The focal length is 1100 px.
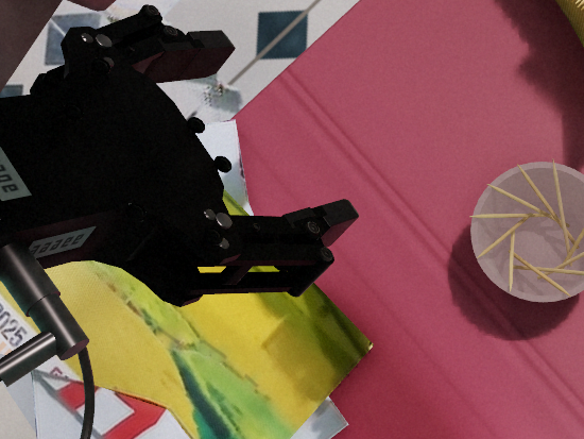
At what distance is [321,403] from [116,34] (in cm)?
25.4

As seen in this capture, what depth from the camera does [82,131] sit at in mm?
321

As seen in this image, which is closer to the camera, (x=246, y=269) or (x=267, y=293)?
(x=246, y=269)

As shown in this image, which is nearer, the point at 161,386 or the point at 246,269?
the point at 246,269

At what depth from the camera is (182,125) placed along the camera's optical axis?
13.69 inches

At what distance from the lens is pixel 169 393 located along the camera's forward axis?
0.572 meters

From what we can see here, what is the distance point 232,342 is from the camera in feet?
1.871

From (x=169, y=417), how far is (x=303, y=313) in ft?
0.276

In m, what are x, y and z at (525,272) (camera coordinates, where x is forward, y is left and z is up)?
(0.549, -0.117, -0.027)

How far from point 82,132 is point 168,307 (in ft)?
0.885

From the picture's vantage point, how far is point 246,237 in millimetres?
342

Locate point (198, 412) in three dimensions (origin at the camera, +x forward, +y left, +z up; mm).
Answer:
(567, 46, -95)

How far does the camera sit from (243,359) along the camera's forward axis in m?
0.567

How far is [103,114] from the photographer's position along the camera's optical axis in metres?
0.330

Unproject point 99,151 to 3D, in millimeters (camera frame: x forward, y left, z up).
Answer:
(320, 55, 20)

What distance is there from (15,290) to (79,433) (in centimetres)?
31.0

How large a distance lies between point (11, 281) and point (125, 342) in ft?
0.983

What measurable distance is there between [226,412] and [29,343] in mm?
291

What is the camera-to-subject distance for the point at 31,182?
0.978ft

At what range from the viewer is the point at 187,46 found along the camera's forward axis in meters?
0.382
